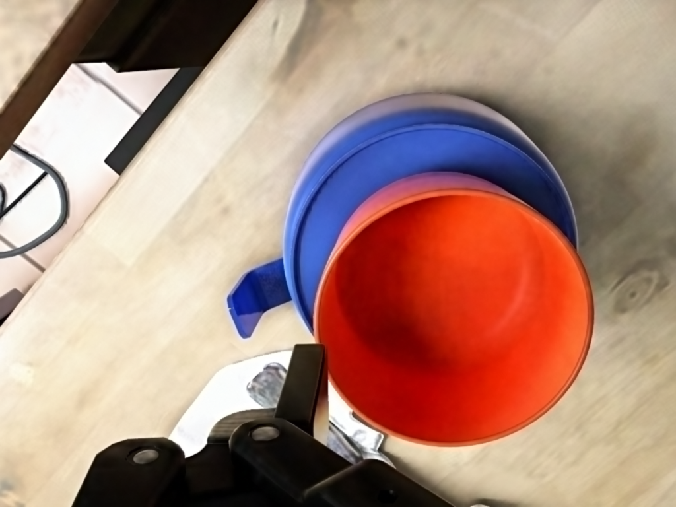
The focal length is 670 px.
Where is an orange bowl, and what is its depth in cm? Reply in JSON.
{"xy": [429, 318], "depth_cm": 22.5}
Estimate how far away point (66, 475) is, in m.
0.311
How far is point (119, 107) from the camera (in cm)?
115.7
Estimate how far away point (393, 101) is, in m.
0.242
